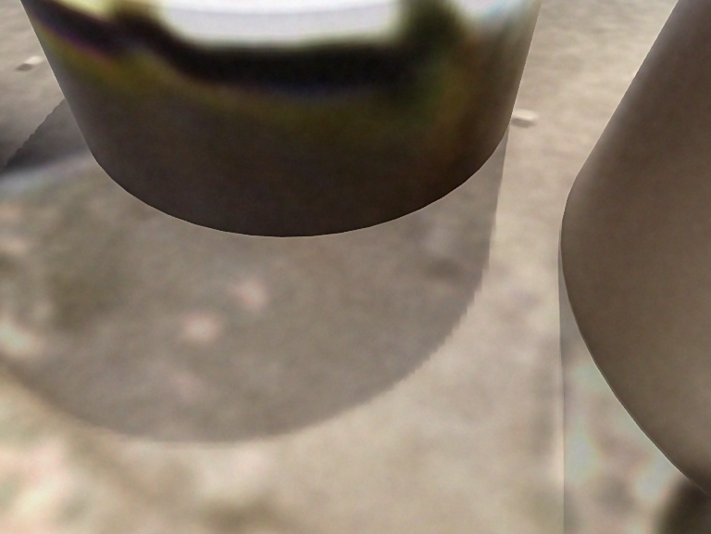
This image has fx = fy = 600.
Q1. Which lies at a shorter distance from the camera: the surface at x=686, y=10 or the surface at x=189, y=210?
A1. surface at x=686, y=10

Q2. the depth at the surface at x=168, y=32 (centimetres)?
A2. 9.3

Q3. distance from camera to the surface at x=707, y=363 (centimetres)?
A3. 8.4

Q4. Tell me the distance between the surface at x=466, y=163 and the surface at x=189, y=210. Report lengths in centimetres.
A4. 6.2

